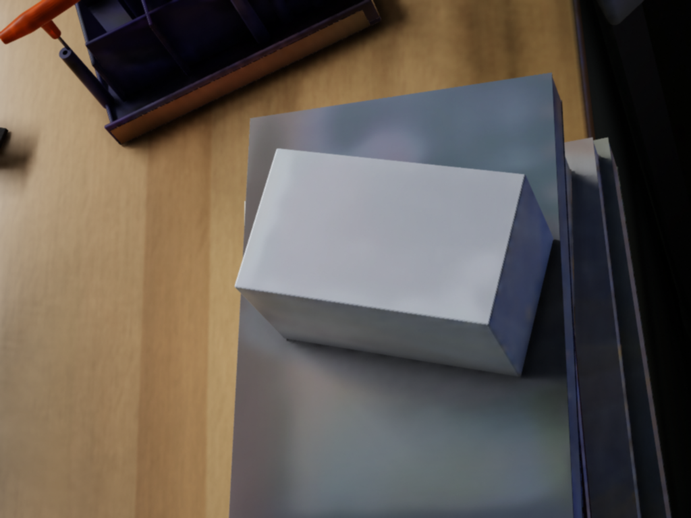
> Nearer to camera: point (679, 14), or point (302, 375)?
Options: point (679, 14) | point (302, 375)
point (302, 375)
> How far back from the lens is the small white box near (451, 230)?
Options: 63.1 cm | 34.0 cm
63.1 cm
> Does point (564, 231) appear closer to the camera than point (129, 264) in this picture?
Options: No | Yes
Yes
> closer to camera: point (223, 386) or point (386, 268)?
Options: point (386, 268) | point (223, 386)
point (386, 268)
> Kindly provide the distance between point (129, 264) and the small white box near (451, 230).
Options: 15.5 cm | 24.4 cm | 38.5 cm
38.5 cm
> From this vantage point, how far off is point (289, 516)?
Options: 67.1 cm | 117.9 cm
67.1 cm
